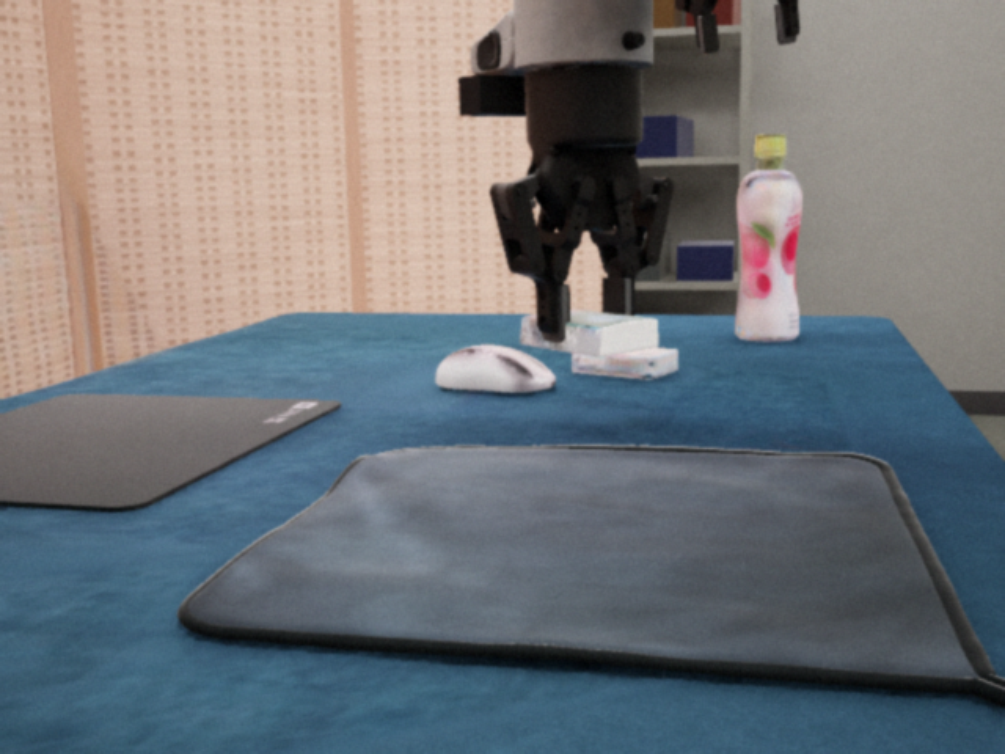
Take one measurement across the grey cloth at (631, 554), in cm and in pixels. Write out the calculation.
Real size ≈ 29.5 cm
Edges: (284, 524), (949, 582)
Size in the image = sqrt((949 - 284)^2 + (582 - 524)^2) = 668 px
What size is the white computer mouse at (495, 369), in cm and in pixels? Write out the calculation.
Real size ≈ 8.8 cm
Edges: (438, 369), (548, 369)
Size in the image = 548 - 438 = 110 px
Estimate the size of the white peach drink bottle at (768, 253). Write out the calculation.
Real size ≈ 18.4 cm
Edges: (767, 340), (770, 155)
Size in the image = sqrt((770 - 767)^2 + (340 - 155)^2) = 185 px
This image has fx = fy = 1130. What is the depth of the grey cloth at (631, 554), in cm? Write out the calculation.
Depth = focal length * real size / size in the image = 1130 * 29.5 / 668 = 49.9 cm
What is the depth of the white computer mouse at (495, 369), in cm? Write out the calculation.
Depth = focal length * real size / size in the image = 1130 * 8.8 / 110 = 90.4 cm
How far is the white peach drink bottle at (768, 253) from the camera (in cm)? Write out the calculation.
Depth = focal length * real size / size in the image = 1130 * 18.4 / 185 = 112.4 cm
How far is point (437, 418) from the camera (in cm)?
80.6
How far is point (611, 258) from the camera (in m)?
0.77
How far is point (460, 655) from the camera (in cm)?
39.6
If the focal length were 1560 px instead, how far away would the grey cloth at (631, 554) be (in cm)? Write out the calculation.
Depth = focal length * real size / size in the image = 1560 * 29.5 / 668 = 68.9 cm
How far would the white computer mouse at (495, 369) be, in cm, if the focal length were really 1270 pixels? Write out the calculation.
Depth = focal length * real size / size in the image = 1270 * 8.8 / 110 = 101.6 cm
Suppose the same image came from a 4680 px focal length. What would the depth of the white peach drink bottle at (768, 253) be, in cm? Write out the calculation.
Depth = focal length * real size / size in the image = 4680 * 18.4 / 185 = 465.5 cm
